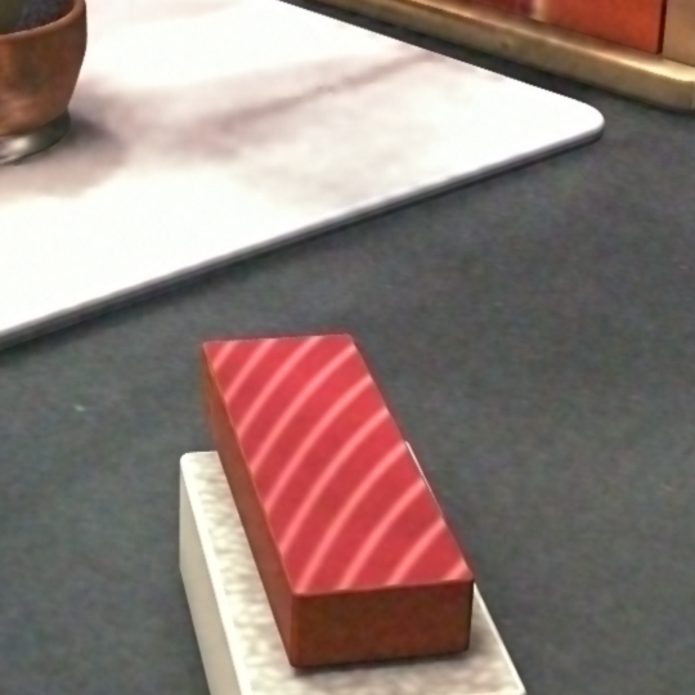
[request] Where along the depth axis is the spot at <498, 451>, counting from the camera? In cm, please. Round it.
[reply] 37
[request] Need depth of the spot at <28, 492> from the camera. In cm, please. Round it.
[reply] 35
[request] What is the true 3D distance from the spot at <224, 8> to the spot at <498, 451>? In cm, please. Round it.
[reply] 25
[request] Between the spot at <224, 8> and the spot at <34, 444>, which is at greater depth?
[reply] spot at <224, 8>
